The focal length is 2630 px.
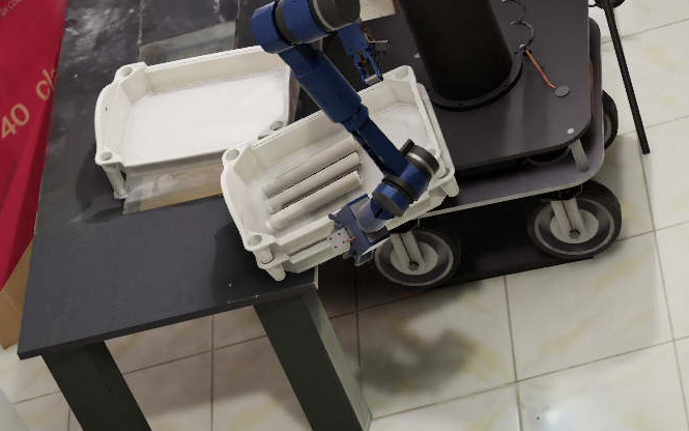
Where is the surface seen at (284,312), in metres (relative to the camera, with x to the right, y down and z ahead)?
(-0.107, 0.173, 4.695)

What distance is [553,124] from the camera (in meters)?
4.780

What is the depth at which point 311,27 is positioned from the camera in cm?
394.0

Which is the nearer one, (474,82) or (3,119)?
(474,82)

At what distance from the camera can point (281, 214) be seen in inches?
182.87

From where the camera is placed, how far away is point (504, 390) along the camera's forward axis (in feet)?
16.030

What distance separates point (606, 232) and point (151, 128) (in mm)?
890

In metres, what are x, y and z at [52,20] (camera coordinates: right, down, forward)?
(-0.600, -0.401, 5.406)

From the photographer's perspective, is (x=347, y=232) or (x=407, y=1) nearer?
(x=347, y=232)

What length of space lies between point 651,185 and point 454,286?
17.10 inches

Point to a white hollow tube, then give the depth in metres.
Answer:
[278, 182], 4.710 metres

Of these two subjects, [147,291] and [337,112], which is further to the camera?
[147,291]

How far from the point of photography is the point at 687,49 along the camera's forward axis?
17.770ft

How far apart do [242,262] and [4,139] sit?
0.817 metres

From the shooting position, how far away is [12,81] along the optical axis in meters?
5.311

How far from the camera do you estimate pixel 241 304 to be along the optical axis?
4655 mm

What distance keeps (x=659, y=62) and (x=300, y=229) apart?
3.827 ft

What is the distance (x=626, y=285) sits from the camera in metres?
4.980
